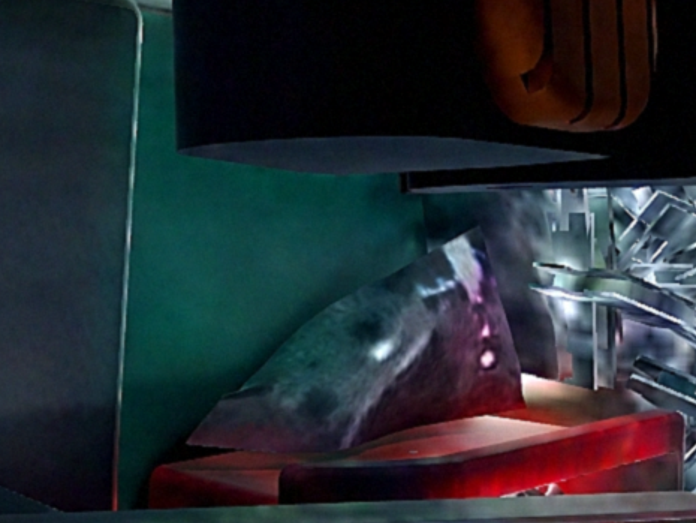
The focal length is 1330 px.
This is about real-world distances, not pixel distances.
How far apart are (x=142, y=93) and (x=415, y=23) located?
12.92 inches

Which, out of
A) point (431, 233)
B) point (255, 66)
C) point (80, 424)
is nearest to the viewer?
point (255, 66)

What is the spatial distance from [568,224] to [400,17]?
399mm

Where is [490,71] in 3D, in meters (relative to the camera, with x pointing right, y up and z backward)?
(0.005, 0.007, -0.049)

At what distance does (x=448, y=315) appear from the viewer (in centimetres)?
39.5

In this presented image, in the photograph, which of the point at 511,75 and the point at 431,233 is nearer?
the point at 511,75

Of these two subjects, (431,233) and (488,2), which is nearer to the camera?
(488,2)

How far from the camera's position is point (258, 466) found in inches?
14.90

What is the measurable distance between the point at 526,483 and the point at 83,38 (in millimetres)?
164

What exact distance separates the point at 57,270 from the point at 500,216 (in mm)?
159

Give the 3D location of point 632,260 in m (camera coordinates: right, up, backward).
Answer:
(0.088, 0.001, -0.429)

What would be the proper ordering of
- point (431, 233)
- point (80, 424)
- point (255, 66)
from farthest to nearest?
point (431, 233) > point (80, 424) > point (255, 66)

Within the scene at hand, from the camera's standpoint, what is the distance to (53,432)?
338mm

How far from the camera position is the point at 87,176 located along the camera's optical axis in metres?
0.339

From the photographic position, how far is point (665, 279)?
43.0 cm

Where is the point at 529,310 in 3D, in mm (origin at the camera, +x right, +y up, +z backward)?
(57, -15, -436)

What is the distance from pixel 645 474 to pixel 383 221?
0.366ft

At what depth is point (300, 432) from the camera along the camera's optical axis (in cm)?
37.3

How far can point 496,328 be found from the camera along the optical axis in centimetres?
41.4

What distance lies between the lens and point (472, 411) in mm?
422

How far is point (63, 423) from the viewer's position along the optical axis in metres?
0.340
